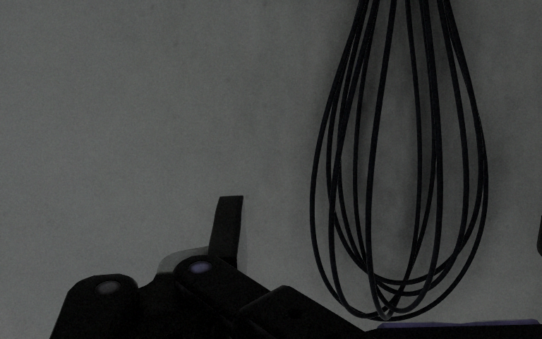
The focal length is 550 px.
Prompt: In gripper-forward terms, how far away is the black whisk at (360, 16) from the tips (centimeters)?
Response: 1.8 cm.

Prompt: With respect to the gripper, is the surface at (227, 115) located on the left or on the right?
Response: Left.

Prompt: Estimate how much forward motion is left before the fingertips draw even with the surface at (305, 49). In centimeters, please.
Response: 4.6 cm.

Prompt: does the gripper need to shift right to line up with the surface at (185, 228)
Response: No.

